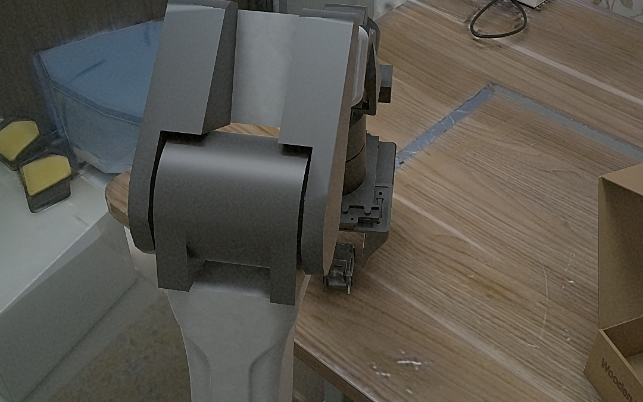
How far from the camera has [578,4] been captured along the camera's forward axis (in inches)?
48.48

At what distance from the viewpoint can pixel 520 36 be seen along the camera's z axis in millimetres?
1170

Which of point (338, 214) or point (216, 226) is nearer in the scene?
point (216, 226)

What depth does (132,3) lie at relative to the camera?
2388mm

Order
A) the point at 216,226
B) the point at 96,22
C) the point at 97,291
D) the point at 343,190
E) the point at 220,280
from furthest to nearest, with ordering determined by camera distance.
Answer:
1. the point at 96,22
2. the point at 97,291
3. the point at 343,190
4. the point at 220,280
5. the point at 216,226

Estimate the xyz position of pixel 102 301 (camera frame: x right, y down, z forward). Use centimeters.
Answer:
(-49.2, 22.7, 190.0)

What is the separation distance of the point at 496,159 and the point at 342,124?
0.626 metres

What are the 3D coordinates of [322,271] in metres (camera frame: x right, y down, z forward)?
(0.001, 0.032, 0.386)

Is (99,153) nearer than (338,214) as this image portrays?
No

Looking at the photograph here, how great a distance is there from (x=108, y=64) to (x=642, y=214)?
4.812ft

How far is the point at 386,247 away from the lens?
34.68 inches

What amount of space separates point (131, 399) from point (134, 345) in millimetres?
141

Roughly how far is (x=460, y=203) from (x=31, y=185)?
1.179 meters

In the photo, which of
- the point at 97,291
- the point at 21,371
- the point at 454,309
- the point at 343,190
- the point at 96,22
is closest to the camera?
the point at 343,190

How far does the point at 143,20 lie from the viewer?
244.6 cm

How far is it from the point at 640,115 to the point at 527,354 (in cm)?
41.3

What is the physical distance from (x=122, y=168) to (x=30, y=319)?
619 mm

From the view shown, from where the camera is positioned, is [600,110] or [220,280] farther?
[600,110]

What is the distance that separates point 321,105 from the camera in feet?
1.238

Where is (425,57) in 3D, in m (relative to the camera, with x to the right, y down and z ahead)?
(0.140, -0.193, 1.135)

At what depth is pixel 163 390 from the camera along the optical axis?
5.830ft

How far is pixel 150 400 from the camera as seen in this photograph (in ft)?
5.775

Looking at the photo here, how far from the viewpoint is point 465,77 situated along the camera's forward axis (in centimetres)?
110.0
